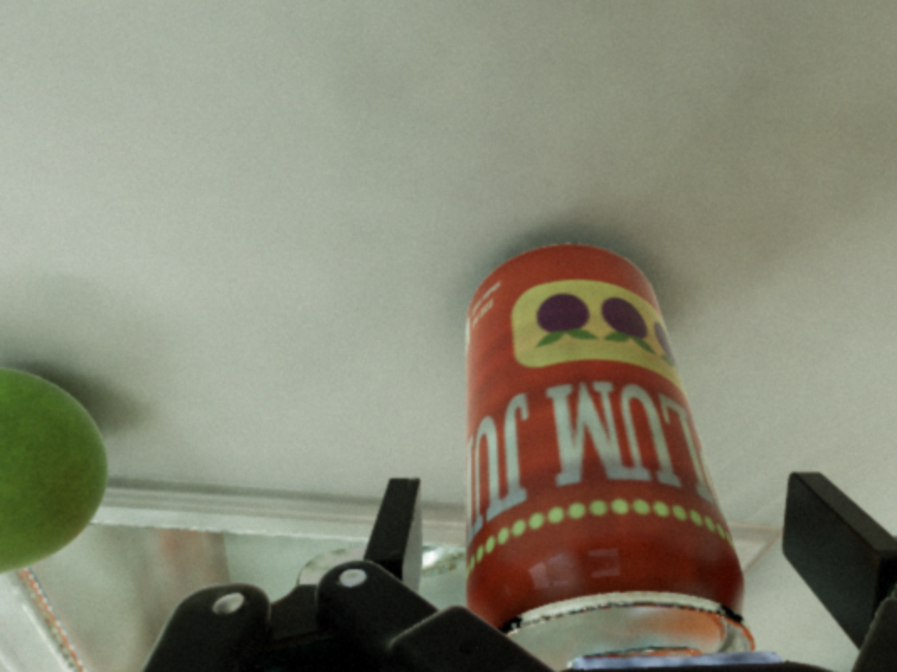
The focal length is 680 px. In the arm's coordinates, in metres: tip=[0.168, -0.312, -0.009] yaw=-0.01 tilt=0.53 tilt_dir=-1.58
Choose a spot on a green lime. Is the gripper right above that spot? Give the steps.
Green lime: at (0, 509)
Where the gripper would land: (570, 350)
Offset right in the image ≈ -0.157 m
Offset up in the image ≈ -0.015 m
Image right, in the arm's axes = (cos(yaw), sin(yaw)) = (cos(-0.01), sin(-0.01)) = (1.000, -0.010)
Image up, in the arm's axes = (-sin(yaw), cos(yaw)) = (0.010, 1.000)
Move = offset right * image right + offset up * image up = -0.157 * (1.000, -0.010) + (-0.015) * (0.010, 1.000) = (-0.157, -0.013) m
Target = tip + move = (0.168, -0.312) + (-0.157, -0.013) = (0.011, -0.325) m
Length of the move = sqrt((-0.157)^2 + (-0.013)^2) = 0.158 m
Lined up (within 0.02 m)? 0.158 >= 0.02, so no
